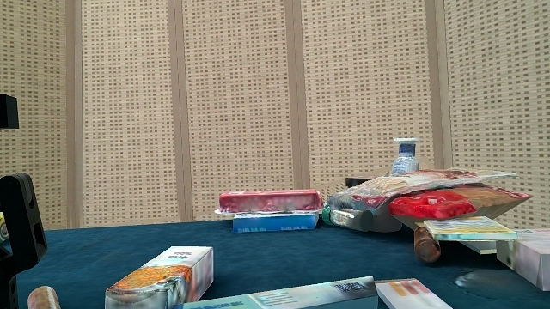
From the camera, how far is the red package at pixel (311, 198)?

Roughly 67.1 centimeters.

Check the photo: how much farther is pixel (358, 24) than pixel (524, 131)?

Roughly 28.4 centimeters farther from the camera.

How much distance lies between the yellow package at pixel (492, 233) and the red package at pixel (311, 198), point to point?

Roughly 31.9 centimeters in a straight line.

Please report the distance between the lens and the yellow package at pixel (492, 233).

It's about 40.9 centimeters away.

How far from the camera would you say pixel (544, 211) is?

Roughly 102.3 centimeters from the viewpoint.

How far does the camera sit from pixel (549, 215)?

101.3 centimeters.

